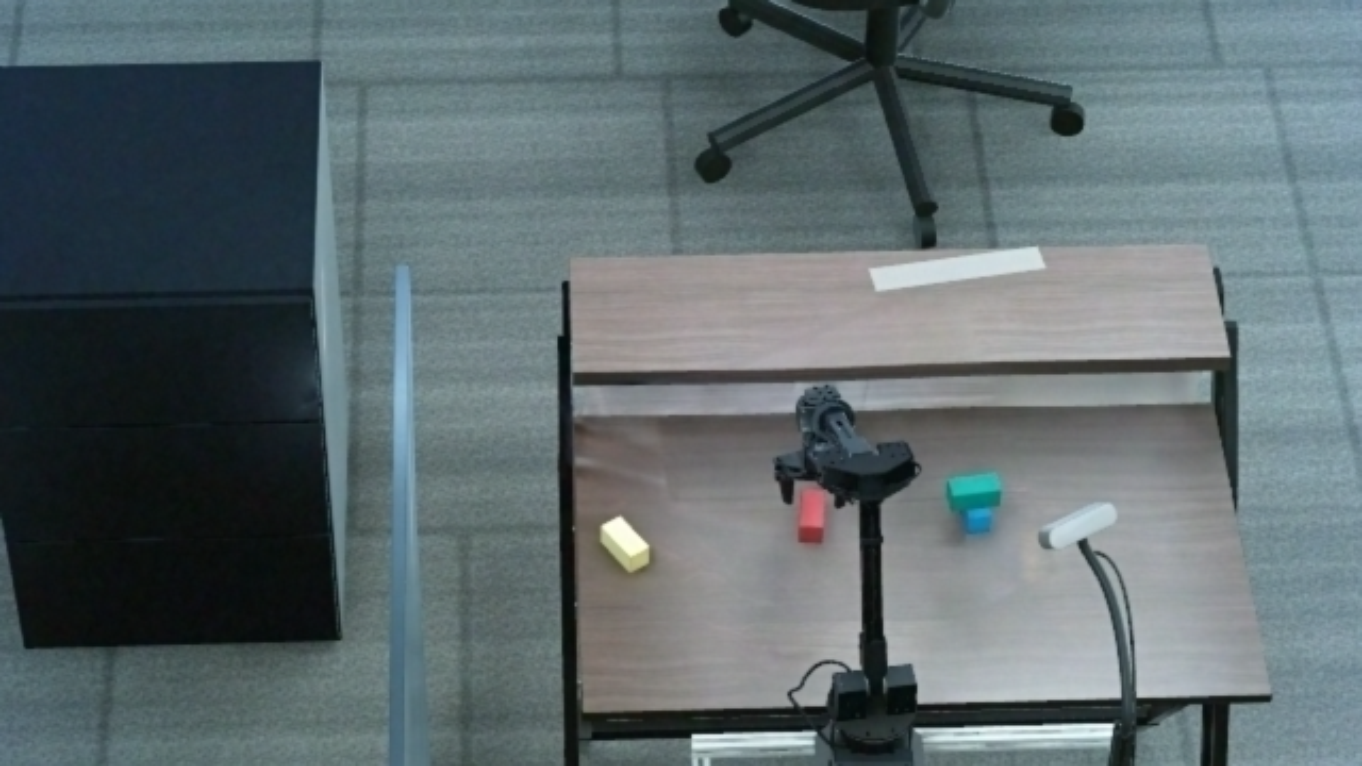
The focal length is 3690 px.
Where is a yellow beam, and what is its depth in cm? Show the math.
Position in the image: (633, 545)
Endpoints: (606, 523), (644, 565)
Span in the image = √((644 - 606)² + (565 - 523)²) = 57 px
True span ≈ 6.8 cm
Depth = focal length · true span / span in the image = 3690 · 6.8 / 57 = 440.2 cm
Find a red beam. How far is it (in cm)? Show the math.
Position in the image: (818, 501)
Endpoints: (810, 542), (813, 489)
Span in the image = √((813 - 810)² + (542 - 489)²) = 53 px
True span ≈ 6.7 cm
Depth = focal length · true span / span in the image = 3690 · 6.7 / 53 = 466.5 cm
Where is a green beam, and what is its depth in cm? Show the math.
Position in the image: (958, 496)
Endpoints: (947, 496), (999, 489)
Span in the image = √((999 - 947)² + (496 - 489)²) = 52 px
True span ≈ 6.4 cm
Depth = focal length · true span / span in the image = 3690 · 6.4 / 52 = 454.2 cm
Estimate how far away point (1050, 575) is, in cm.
437.4
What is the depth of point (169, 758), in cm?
507.9
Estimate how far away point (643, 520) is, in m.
4.428
